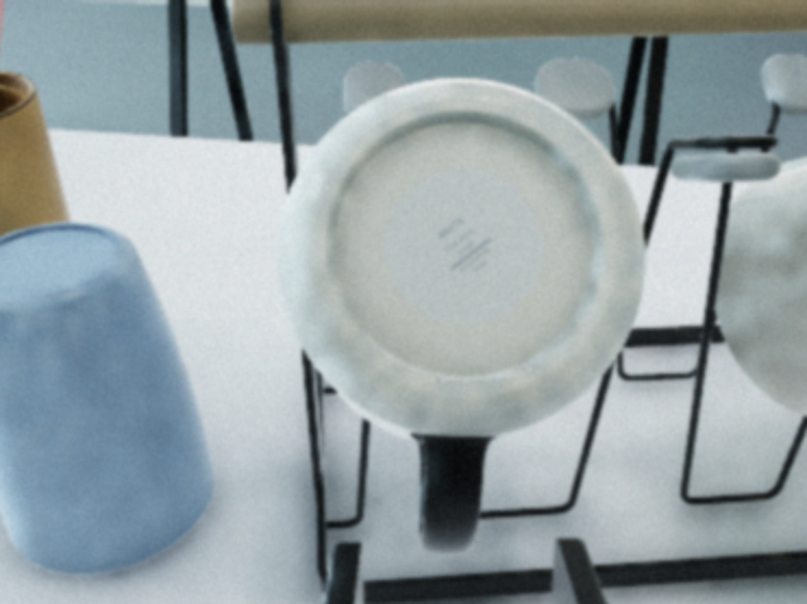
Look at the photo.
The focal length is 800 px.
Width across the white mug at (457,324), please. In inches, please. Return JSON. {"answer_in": 3.2}
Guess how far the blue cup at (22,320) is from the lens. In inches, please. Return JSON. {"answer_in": 9.2}
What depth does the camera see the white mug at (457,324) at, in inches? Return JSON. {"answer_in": 7.2}
